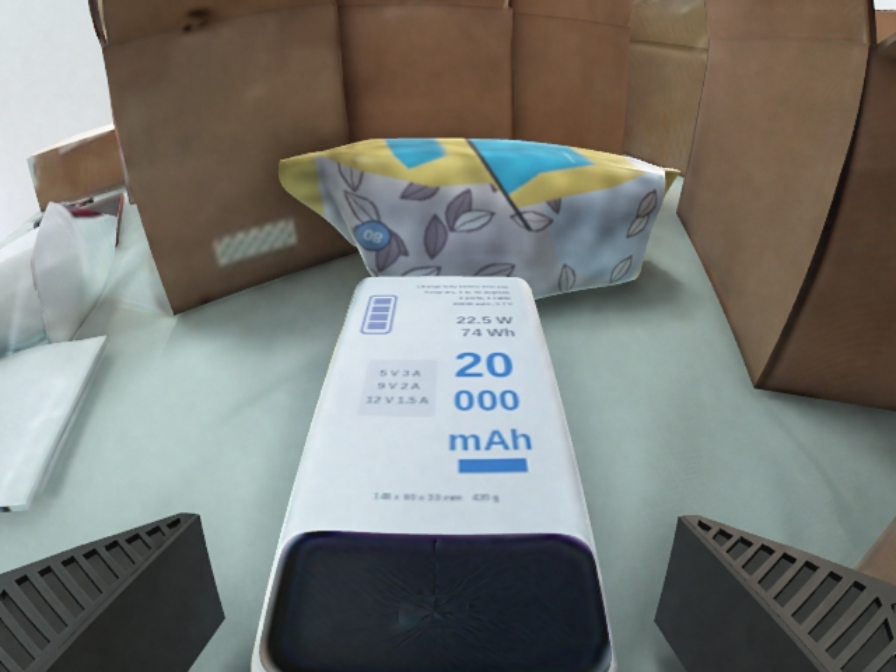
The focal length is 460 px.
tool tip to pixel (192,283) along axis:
11.5 centimeters
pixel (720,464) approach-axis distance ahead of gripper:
3.5 centimeters
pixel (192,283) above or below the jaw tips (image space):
above
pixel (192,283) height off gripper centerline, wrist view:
6.1 centimeters up
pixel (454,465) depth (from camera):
10.1 centimeters
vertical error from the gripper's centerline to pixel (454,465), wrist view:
1.7 centimeters up
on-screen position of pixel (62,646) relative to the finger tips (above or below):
below
